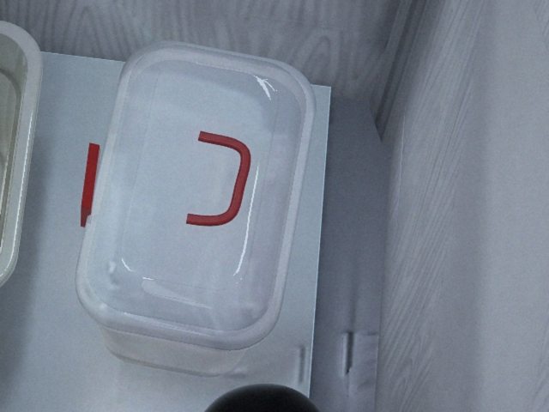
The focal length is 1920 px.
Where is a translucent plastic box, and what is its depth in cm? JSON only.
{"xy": [200, 141], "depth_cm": 146.4}
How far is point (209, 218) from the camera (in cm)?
143.3
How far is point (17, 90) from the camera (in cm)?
150.5
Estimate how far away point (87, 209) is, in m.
1.45
